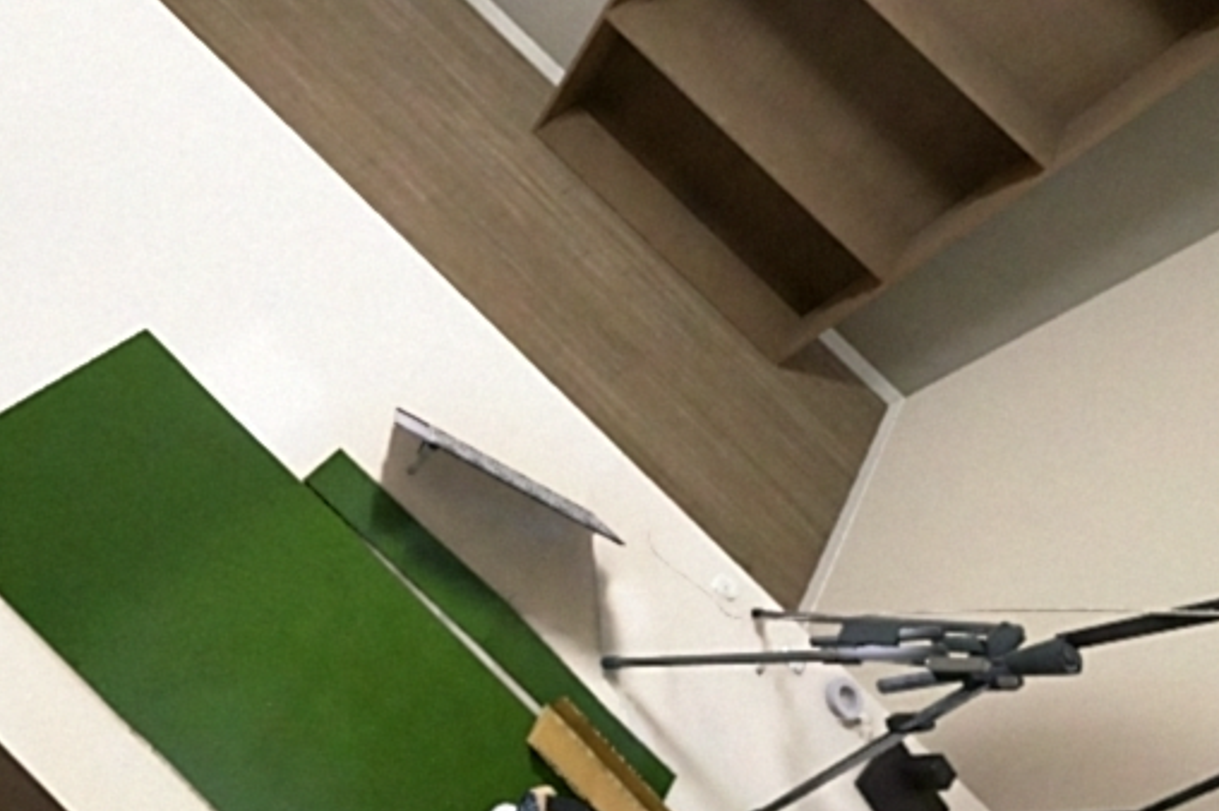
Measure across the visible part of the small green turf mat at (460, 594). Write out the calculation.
Actual size: about 62.1 cm
Edges: (321, 462), (669, 792)
Apparent size = sqrt((669 - 321)^2 + (792 - 462)^2) = 480 px
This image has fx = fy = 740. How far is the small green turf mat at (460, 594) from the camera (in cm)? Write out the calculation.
Distance = focal length * actual size / apparent size = 740 * 62.1 / 480 = 95.7 cm
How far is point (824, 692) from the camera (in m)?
1.141
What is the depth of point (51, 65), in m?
1.074
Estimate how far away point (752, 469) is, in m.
2.332
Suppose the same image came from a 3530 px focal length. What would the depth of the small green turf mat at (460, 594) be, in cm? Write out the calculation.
Distance = focal length * actual size / apparent size = 3530 * 62.1 / 480 = 456.7 cm
